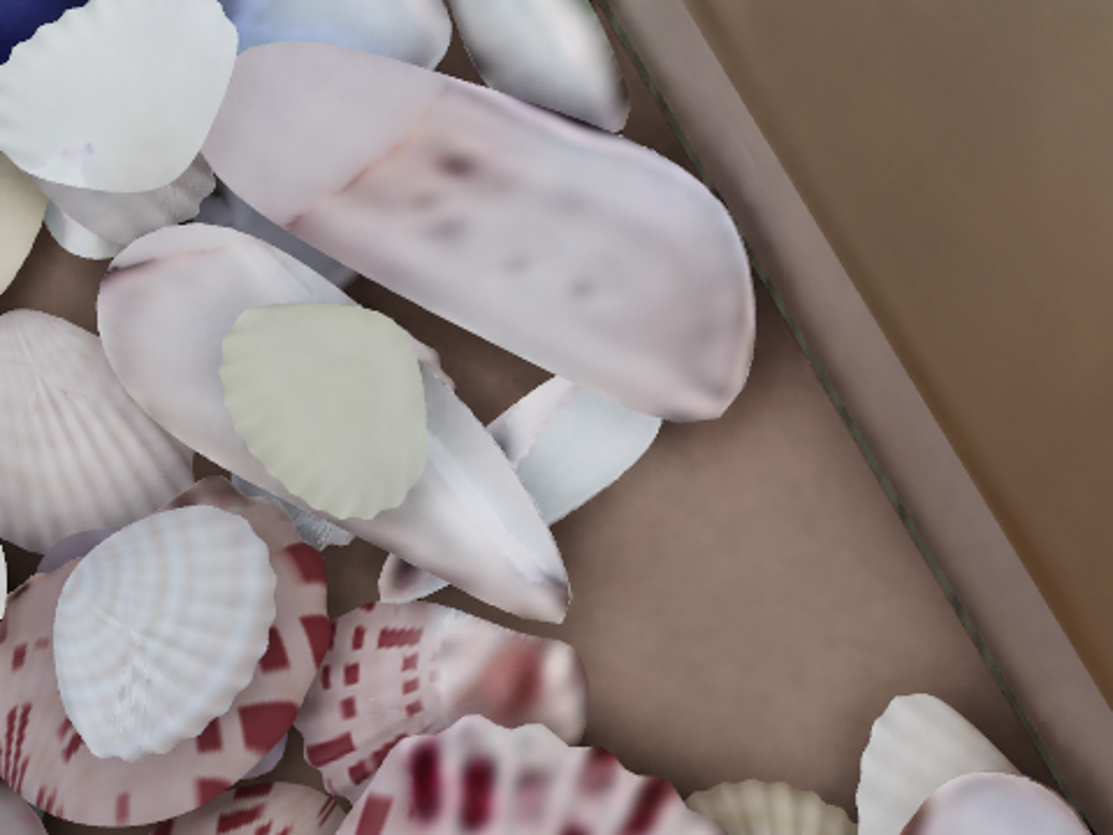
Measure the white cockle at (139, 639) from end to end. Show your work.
Physical size ≈ 2.2 cm
Endpoints: (56, 665), (273, 599)
Size in the image = √((273 - 56)² + (665 - 599)²) = 227 px
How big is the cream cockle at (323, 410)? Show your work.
Physical size ≈ 2.1 cm
Endpoints: (323, 304), (323, 509)
Size in the image = 509 - 304 = 205 px
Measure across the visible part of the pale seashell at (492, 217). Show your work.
Physical size ≈ 2.4 cm
Endpoints: (442, 317), (547, 108)
Size in the image = √((547 - 442)² + (317 - 108)²) = 234 px
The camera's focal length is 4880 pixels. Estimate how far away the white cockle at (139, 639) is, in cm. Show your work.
Distance from the camera = focal length · physical size / size in the image = 4880 · 2.2 / 227 = 47.3 cm
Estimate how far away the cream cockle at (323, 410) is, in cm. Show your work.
Distance from the camera = focal length · physical size / size in the image = 4880 · 2.1 / 205 = 50.0 cm
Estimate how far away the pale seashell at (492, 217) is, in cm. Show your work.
Distance from the camera = focal length · physical size / size in the image = 4880 · 2.4 / 234 = 50.1 cm
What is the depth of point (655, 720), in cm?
47.7
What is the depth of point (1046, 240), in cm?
42.6
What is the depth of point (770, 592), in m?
0.481
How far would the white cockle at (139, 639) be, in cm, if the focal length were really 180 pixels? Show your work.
Distance from the camera = focal length · physical size / size in the image = 180 · 2.2 / 227 = 1.7 cm
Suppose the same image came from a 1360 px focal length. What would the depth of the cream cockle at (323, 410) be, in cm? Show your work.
Distance from the camera = focal length · physical size / size in the image = 1360 · 2.1 / 205 = 13.9 cm
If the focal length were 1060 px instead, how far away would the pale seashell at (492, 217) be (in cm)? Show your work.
Distance from the camera = focal length · physical size / size in the image = 1060 · 2.4 / 234 = 10.9 cm
